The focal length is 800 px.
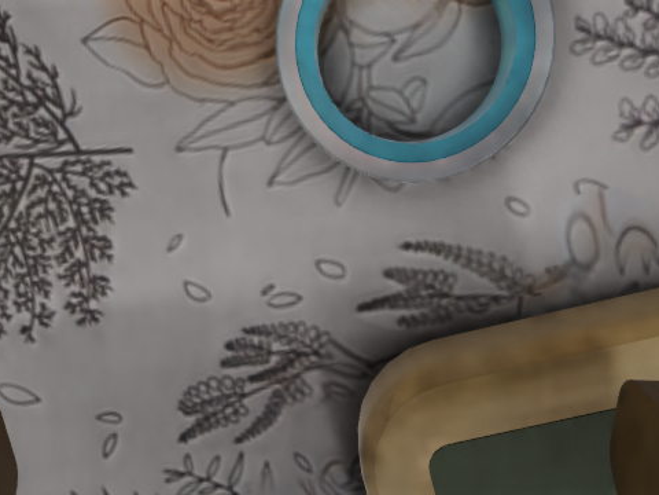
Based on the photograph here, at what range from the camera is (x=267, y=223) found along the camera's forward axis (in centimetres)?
14.3

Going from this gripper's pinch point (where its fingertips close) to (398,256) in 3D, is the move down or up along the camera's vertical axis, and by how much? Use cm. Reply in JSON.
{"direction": "up", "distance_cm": 2.0}

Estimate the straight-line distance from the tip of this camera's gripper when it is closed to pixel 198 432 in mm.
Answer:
57

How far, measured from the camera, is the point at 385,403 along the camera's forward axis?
129 mm

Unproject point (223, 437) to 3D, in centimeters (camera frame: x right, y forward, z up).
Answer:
(-2.0, 14.9, -3.6)

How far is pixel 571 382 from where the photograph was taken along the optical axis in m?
0.12

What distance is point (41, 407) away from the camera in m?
0.15

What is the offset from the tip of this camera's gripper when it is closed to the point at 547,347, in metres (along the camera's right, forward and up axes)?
(0.037, 0.028, 0.006)

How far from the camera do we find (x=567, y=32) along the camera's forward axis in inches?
5.35

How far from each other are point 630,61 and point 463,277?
1.81 inches

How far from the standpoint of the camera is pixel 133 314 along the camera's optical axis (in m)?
0.15

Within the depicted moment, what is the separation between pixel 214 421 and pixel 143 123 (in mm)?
57

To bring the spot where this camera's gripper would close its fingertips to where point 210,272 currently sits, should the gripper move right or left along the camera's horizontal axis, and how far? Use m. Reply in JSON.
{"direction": "left", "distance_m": 0.019}

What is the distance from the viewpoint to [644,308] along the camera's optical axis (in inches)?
5.12

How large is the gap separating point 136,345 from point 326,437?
1.55 inches

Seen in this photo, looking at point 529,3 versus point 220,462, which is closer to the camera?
point 529,3

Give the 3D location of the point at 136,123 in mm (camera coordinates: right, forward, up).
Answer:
(-34, 140, 22)

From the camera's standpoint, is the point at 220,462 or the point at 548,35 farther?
the point at 220,462

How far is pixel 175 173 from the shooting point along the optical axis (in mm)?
142

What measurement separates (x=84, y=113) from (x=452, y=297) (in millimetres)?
74

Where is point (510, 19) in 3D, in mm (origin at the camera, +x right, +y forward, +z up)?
(28, 127, 36)

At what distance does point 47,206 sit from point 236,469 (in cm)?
6.0

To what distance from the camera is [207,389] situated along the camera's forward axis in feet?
0.48

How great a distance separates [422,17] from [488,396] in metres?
0.06
